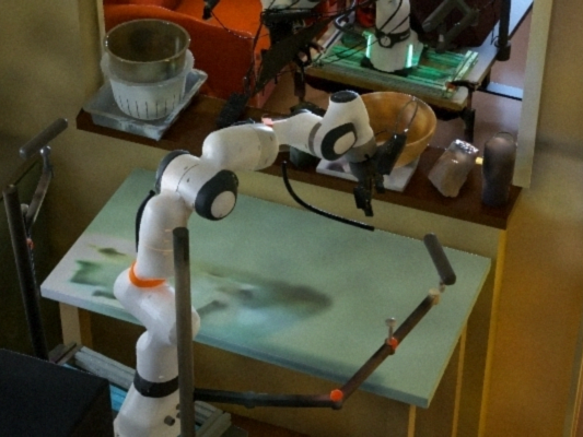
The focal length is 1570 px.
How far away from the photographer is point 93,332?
511.4 cm

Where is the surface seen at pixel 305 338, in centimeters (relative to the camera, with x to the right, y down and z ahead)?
(3.6, 30.6, 401.1)

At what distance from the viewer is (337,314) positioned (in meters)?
4.09

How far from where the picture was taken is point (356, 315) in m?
4.08

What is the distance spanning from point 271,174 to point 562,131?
0.81 m

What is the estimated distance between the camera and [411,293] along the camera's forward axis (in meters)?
4.15

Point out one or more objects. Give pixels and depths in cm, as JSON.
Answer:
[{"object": "metallic bowl", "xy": [149, 58], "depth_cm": 455.8}, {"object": "white colander", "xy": [147, 96], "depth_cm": 440.6}, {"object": "dark tumbler", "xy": [497, 155], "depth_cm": 408.3}]

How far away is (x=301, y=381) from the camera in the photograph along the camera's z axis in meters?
4.88

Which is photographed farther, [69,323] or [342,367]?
[69,323]

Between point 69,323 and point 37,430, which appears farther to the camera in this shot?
point 69,323

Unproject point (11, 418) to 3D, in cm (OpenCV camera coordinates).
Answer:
(-59.9, 43.0, 336.2)

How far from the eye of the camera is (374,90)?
5.32 metres

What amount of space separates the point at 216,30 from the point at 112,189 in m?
1.19

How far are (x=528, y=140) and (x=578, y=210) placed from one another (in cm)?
24.7

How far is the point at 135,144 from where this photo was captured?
4.57 m

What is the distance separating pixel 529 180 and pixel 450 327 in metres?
0.49

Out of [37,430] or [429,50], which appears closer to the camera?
[37,430]

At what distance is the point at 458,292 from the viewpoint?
415.8 centimetres
